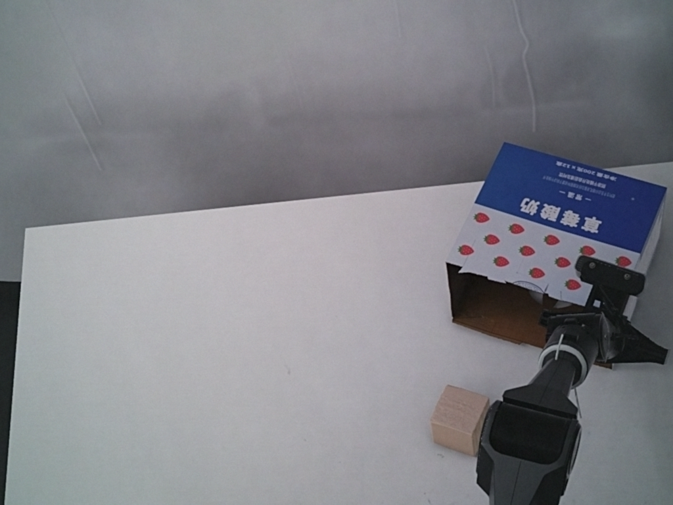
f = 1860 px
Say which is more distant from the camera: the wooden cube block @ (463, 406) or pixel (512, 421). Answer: The wooden cube block @ (463, 406).
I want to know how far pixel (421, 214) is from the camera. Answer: ~2.59 metres.
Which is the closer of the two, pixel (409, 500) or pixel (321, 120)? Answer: Pixel (409, 500).
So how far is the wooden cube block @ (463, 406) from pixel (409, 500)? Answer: ~0.14 metres.
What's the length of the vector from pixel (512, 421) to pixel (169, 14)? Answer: ~1.01 metres.
